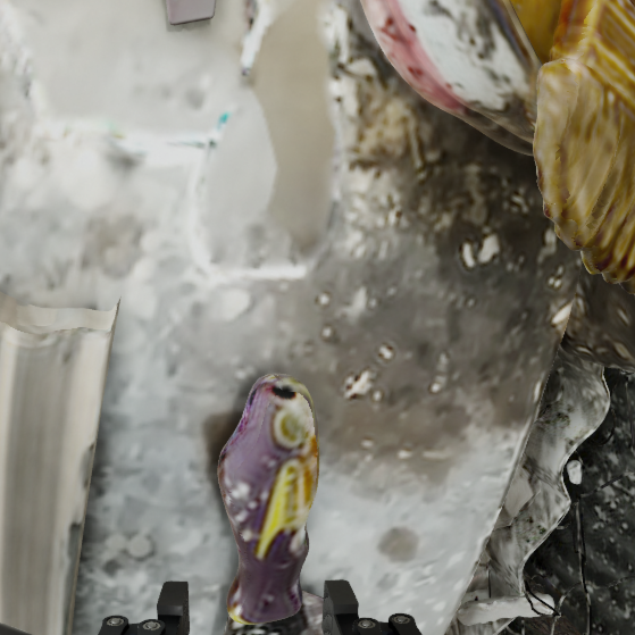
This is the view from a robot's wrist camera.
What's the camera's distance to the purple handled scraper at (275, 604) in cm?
18 cm
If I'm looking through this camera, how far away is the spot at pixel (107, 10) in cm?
15 cm
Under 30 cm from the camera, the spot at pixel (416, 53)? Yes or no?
yes
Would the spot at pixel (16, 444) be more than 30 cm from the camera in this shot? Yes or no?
no
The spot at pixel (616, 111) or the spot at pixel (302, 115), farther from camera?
the spot at pixel (302, 115)
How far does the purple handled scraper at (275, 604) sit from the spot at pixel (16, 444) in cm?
11 cm
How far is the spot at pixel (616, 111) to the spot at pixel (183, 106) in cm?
12 cm
